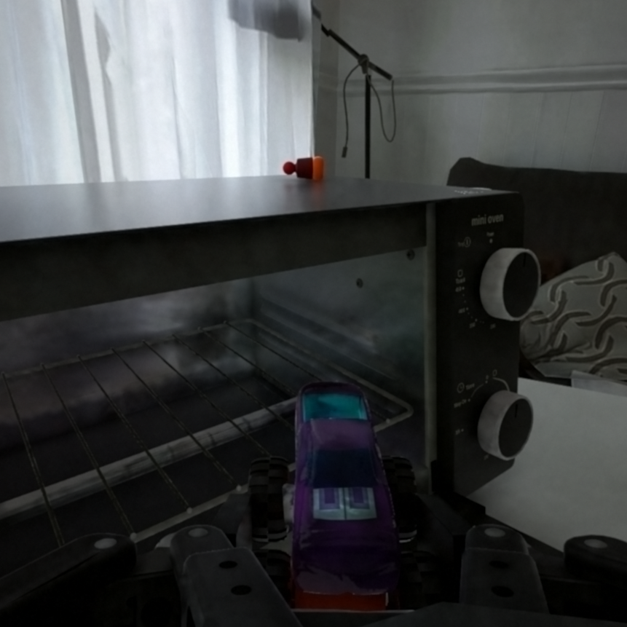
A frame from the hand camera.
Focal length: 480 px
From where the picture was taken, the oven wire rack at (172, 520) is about 197 mm away.
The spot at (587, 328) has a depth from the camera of 1170 mm.
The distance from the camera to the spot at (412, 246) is 258 mm.
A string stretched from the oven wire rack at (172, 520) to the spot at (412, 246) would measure 175 mm.
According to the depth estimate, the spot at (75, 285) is 159 mm from the camera.
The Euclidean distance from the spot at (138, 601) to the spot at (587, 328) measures 1278 mm.
